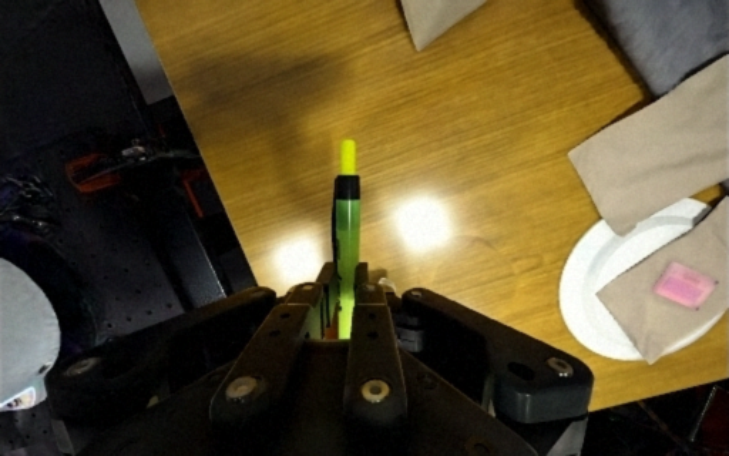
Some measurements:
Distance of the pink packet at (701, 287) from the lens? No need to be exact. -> About 26 centimeters
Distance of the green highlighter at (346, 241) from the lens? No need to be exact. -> About 14 centimeters
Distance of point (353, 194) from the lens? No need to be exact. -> About 13 centimeters
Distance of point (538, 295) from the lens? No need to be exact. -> About 28 centimeters
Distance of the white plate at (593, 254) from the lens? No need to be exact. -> About 26 centimeters
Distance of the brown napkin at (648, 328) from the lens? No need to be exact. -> About 27 centimeters
